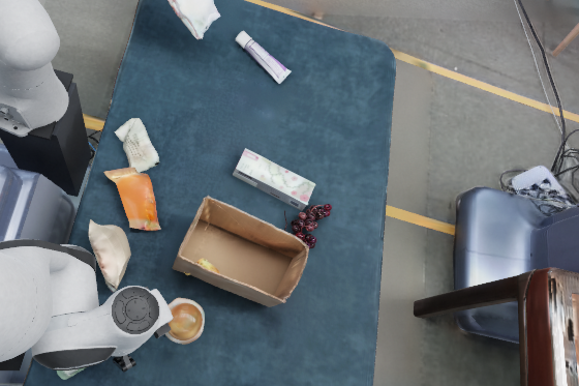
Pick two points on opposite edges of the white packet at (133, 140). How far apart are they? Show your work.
Physical span ≈ 11.5 cm
Endpoints: (125, 123), (147, 169)
Span in pixels = √((147 − 125)² + (169 − 123)²) = 51 px
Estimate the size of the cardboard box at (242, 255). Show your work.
Physical span ≈ 25.6 cm
Endpoints: (187, 230), (298, 281)
Span in pixels = √((298 − 187)² + (281 − 230)²) = 122 px
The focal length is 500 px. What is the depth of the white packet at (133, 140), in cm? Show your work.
Distance from the camera = focal length × physical span / span in pixels = 500 × 11.5 / 51 = 112.7 cm
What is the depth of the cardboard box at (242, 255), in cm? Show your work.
Distance from the camera = focal length × physical span / span in pixels = 500 × 25.6 / 122 = 104.9 cm
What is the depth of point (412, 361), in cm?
197.2
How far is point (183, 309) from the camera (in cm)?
102.6
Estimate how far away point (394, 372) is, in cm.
193.9
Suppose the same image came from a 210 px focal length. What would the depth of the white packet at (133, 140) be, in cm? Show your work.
Distance from the camera = focal length × physical span / span in pixels = 210 × 11.5 / 51 = 47.4 cm
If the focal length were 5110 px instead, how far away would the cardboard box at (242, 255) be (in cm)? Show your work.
Distance from the camera = focal length × physical span / span in pixels = 5110 × 25.6 / 122 = 1072.3 cm
